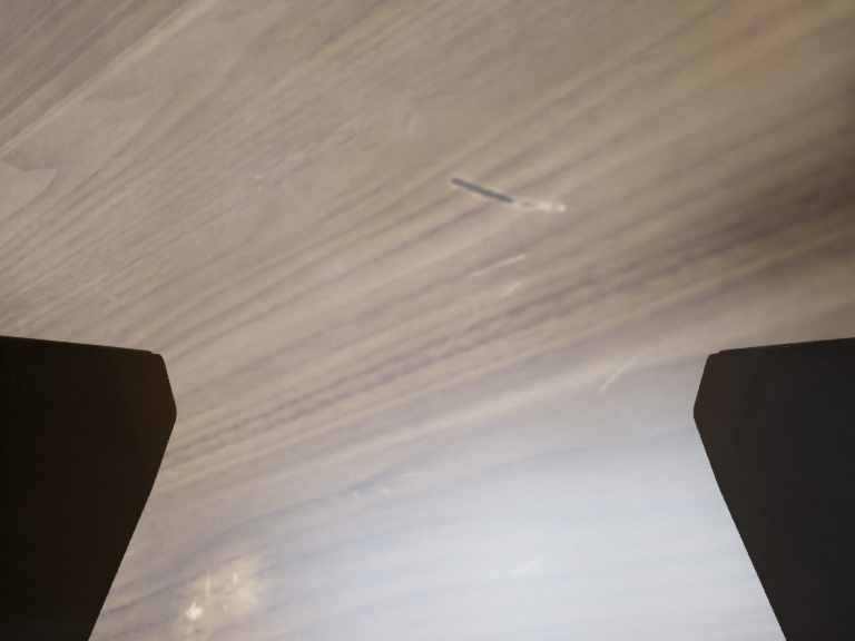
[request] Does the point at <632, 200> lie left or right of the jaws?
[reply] right
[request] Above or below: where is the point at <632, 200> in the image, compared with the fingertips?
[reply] above
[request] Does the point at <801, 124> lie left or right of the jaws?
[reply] right
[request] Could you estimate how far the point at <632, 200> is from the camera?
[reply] 0.218 meters
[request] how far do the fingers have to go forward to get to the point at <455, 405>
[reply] 0.090 meters
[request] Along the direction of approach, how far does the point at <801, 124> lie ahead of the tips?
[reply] 0.101 meters
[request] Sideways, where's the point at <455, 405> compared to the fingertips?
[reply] right by 0.007 meters
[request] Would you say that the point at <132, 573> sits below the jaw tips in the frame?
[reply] yes
